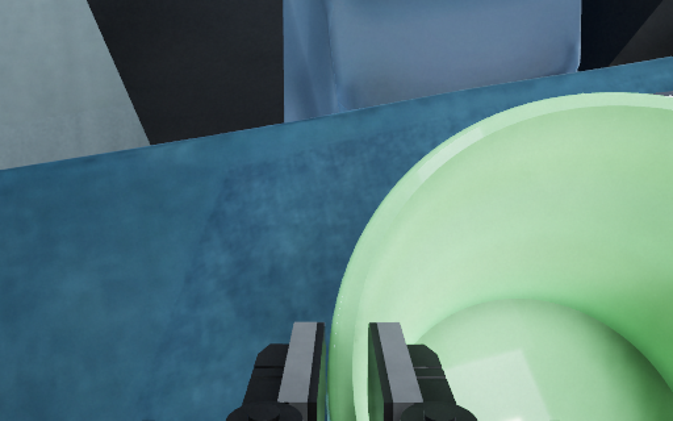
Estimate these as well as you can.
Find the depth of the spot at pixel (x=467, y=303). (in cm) It's about 25.6 centimetres away.
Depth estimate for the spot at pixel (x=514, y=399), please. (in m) About 0.243 metres from the camera.
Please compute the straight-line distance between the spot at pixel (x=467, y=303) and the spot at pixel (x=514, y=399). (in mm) That's roughly 40 millimetres.
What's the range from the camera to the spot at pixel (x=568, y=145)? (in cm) The camera is 17.7 centimetres from the spot at pixel (x=568, y=145).
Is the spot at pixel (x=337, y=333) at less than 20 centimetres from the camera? yep
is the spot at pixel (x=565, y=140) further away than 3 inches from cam yep
